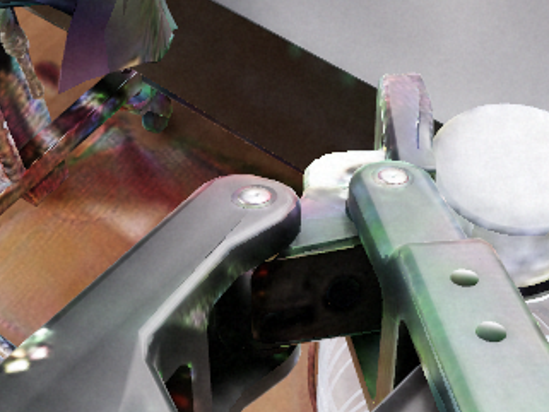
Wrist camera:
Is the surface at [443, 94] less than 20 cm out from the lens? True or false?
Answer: false
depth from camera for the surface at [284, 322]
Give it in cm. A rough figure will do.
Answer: about 12 cm
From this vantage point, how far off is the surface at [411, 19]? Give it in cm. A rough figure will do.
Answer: about 48 cm
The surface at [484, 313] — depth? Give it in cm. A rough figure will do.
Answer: about 9 cm
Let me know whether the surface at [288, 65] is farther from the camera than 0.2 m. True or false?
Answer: true
